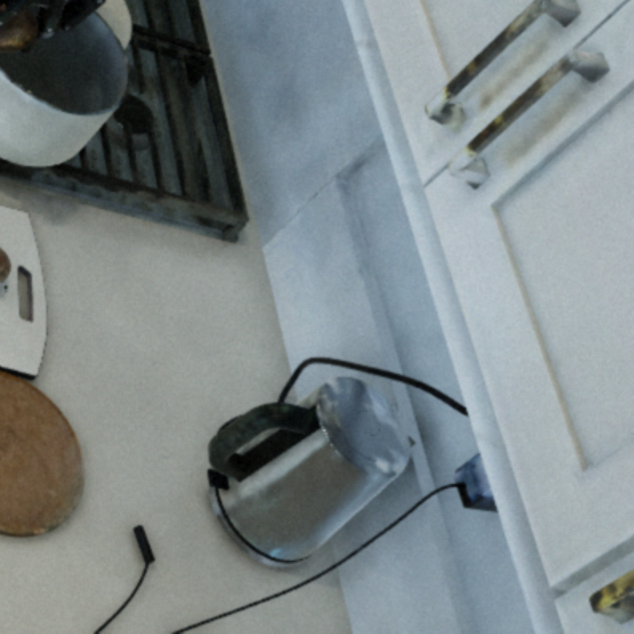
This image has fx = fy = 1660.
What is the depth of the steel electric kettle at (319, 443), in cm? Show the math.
True size ~ 20.7 cm
Endpoints: (231, 523), (378, 390)
Size in pixels = sqrt((378 - 231)**2 + (523 - 390)**2) = 198 px
Depth = focal length * true size / size in pixels = 1660 * 20.7 / 198 = 173.5 cm
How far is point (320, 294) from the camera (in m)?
1.946
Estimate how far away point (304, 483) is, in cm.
167.6
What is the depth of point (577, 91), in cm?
123.2
